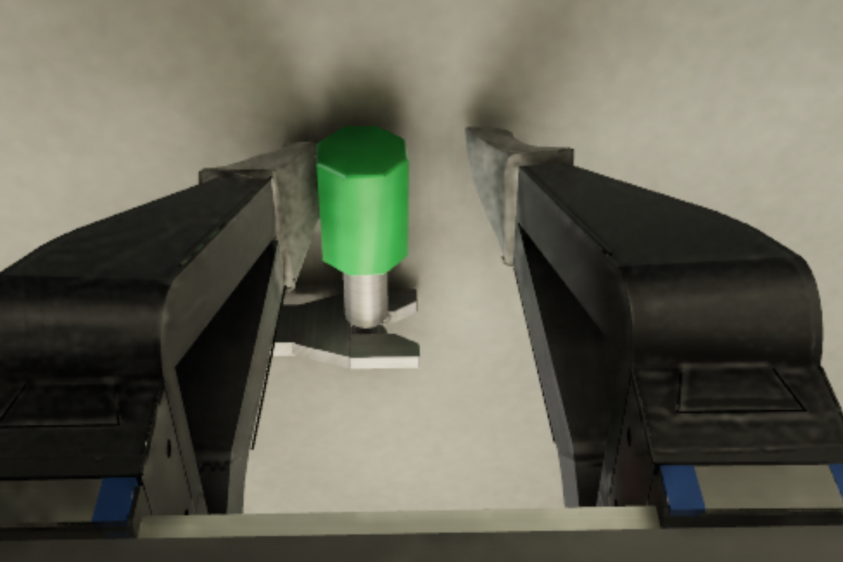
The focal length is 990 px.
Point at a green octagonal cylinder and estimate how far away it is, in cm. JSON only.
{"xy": [348, 197], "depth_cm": 15.9}
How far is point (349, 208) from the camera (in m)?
0.161
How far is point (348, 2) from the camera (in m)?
0.154
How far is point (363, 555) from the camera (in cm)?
8.7
